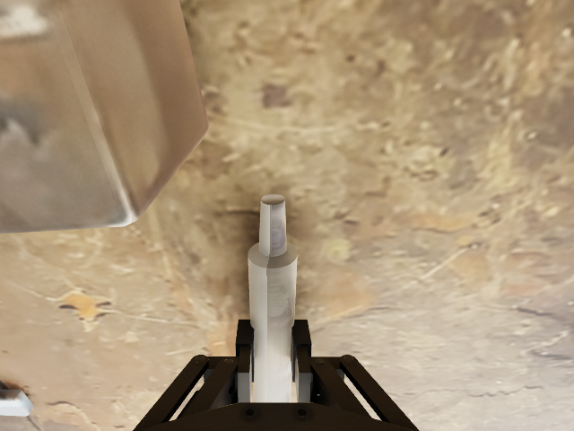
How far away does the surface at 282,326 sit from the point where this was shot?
153 mm.
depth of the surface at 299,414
112 mm.
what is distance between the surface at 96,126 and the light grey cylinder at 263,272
86 mm.
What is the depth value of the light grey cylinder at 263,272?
138 mm.
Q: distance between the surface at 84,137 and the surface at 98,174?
7 mm.
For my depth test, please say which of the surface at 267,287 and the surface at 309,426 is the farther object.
The surface at 267,287.
